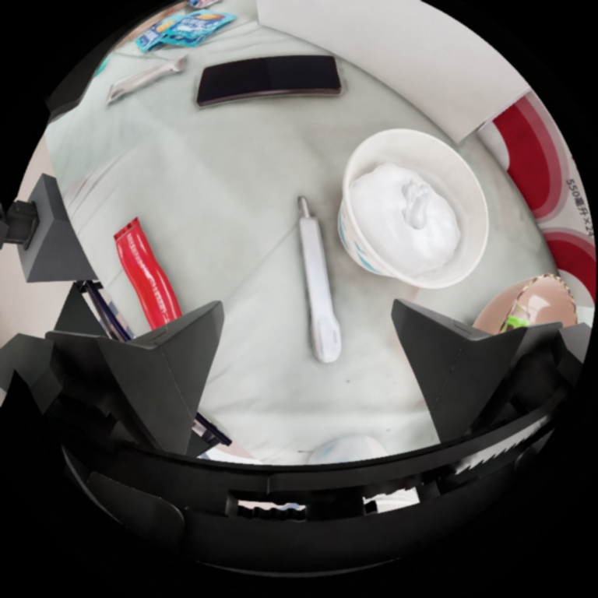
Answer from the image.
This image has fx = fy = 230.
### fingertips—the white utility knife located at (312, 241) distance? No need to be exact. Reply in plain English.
The gap is 0.10 m.

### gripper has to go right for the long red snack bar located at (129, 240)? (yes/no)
No.

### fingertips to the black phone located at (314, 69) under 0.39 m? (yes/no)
Yes.

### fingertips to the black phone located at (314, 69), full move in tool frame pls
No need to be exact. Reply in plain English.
Shift 0.02 m to the right, 0.21 m up and 0.17 m forward.

